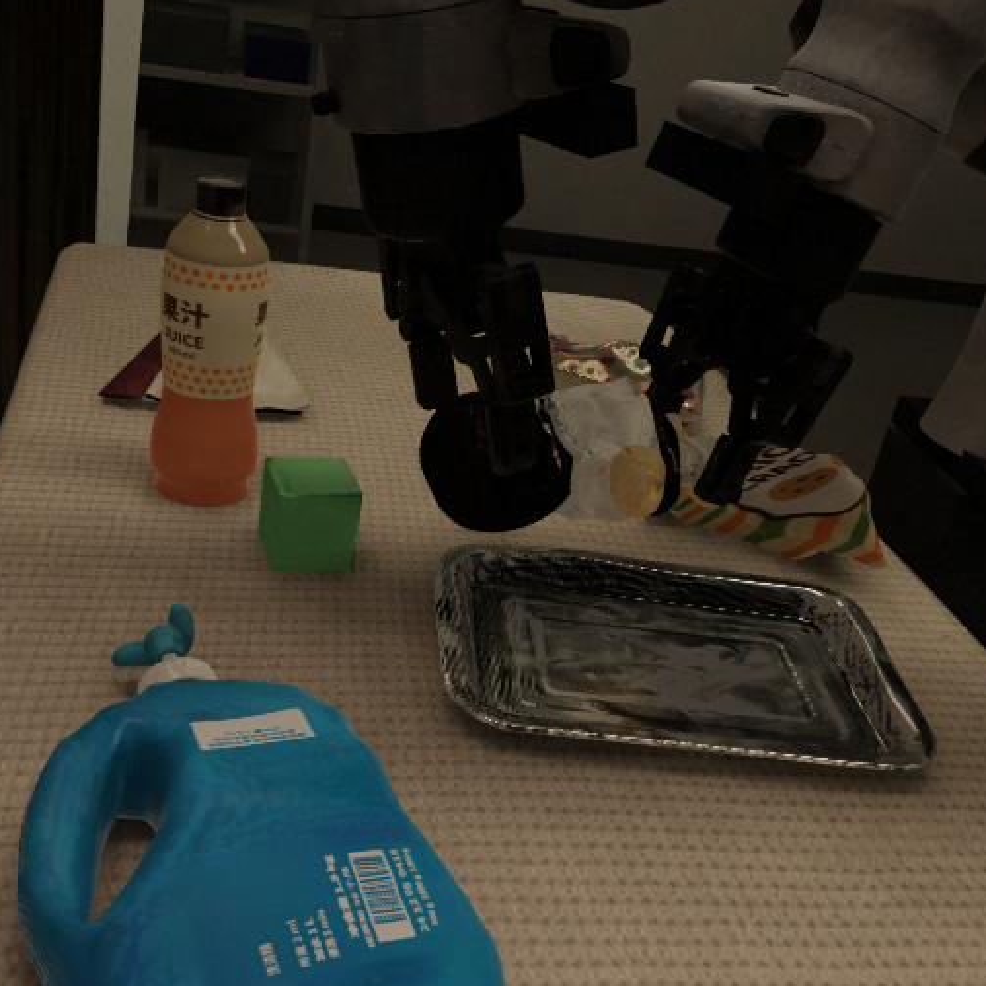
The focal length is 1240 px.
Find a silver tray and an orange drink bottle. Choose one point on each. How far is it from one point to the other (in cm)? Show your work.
Silver tray: at (632, 642), depth ≈ 70.7 cm
Orange drink bottle: at (227, 279), depth ≈ 70.7 cm
Difference across the image ≈ 31.1 cm
Depth difference = 70.7 - 70.7 = 0.0 cm
Total distance = sqrt(difference across the image^2 + depth difference^2) = sqrt(31.1^2 + 0.0^2) = 31.1 cm
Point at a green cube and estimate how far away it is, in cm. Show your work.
Pixel: (306, 519)
Opposite edges: (310, 458), (310, 570)
Apparent span = 570 - 458 = 112 px
Physical span ≈ 6.8 cm
Depth = focal length * physical span / apparent span = 1240 * 6.8 / 112 = 75.3 cm
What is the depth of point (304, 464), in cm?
73.1
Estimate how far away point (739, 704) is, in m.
0.666
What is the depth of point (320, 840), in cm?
42.2
